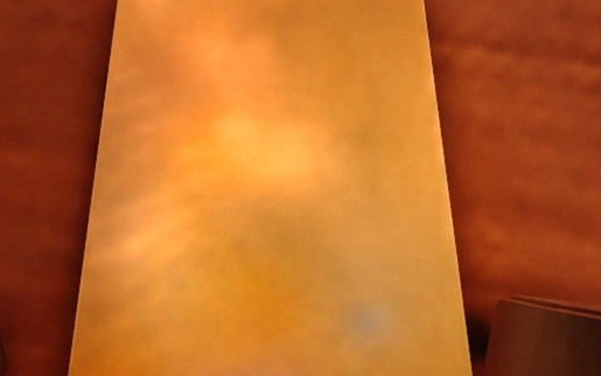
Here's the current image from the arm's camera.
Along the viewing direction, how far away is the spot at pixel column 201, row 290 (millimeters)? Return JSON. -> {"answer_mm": 85}
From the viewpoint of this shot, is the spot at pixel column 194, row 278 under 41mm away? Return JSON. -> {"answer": false}
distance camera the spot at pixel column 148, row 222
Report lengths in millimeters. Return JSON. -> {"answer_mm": 88}
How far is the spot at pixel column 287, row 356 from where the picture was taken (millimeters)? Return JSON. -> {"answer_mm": 81}
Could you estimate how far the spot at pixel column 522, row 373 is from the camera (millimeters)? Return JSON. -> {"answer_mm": 91}
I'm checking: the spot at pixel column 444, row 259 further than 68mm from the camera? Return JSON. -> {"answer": true}
